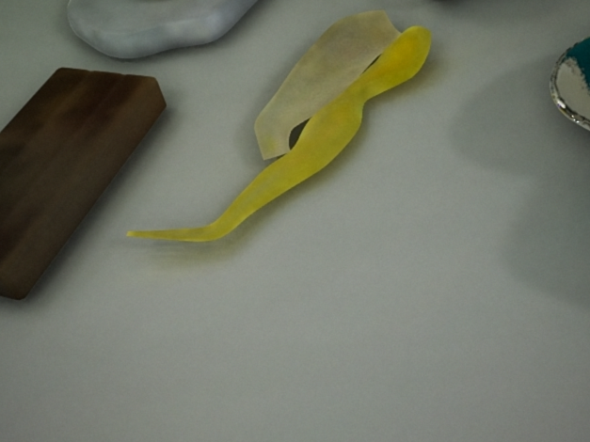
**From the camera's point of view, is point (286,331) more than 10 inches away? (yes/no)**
No.

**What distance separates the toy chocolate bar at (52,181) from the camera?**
7.4 inches.

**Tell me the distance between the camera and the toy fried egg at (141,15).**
9.3 inches.

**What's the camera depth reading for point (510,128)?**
7.3 inches.

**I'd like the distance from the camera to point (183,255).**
7.0 inches.

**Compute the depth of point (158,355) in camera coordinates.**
6.4 inches.

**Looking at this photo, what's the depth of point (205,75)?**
8.8 inches.

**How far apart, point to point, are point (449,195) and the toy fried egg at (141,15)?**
4.4 inches.

